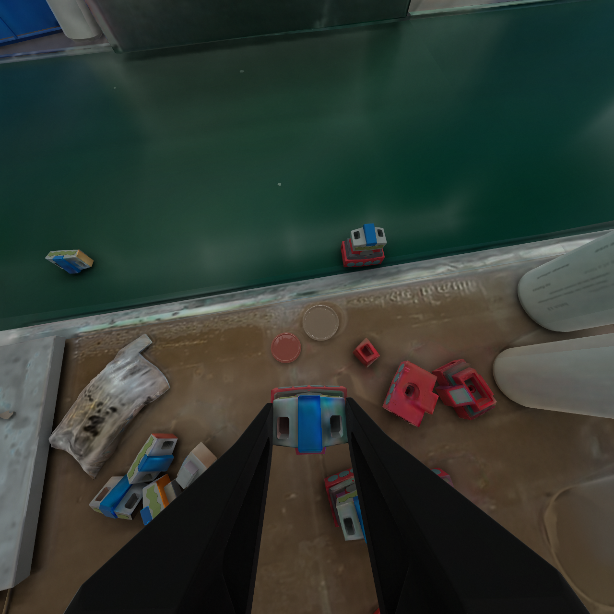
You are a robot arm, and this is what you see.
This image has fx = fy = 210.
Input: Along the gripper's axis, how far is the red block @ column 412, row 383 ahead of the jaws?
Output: 7.3 cm
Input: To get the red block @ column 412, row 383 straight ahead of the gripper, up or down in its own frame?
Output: Down
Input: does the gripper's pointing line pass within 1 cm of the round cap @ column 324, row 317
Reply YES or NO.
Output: NO
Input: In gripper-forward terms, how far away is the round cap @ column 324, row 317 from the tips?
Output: 13.8 cm
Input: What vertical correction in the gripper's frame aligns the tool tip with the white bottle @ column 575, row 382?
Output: Down 1.6 cm
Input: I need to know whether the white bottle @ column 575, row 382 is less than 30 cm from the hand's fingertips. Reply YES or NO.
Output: YES
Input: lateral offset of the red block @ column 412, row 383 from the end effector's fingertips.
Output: Right 9.6 cm
